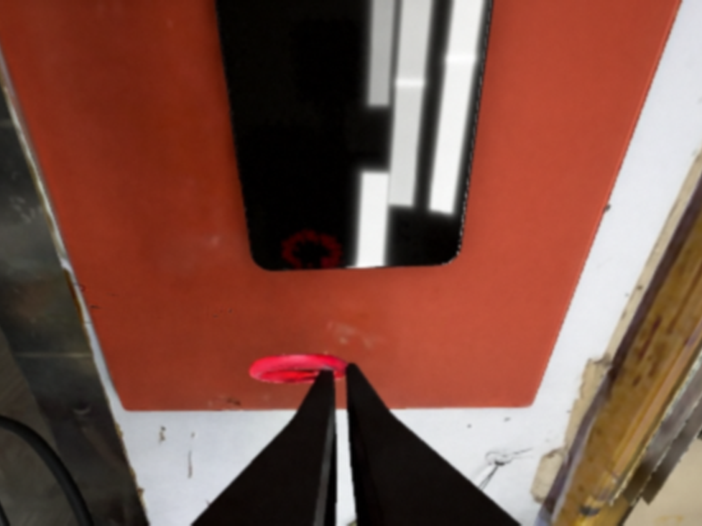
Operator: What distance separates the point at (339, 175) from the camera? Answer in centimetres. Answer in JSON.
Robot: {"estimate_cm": 12.3}
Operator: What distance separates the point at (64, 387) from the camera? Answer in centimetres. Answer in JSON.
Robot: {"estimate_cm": 111.4}
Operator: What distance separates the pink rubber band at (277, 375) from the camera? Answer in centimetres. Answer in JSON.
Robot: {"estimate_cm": 10.9}
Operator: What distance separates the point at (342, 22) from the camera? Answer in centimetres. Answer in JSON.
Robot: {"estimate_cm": 10.4}
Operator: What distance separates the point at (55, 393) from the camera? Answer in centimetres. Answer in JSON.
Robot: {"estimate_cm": 112.4}
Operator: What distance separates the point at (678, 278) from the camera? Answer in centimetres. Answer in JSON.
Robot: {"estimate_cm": 15.4}
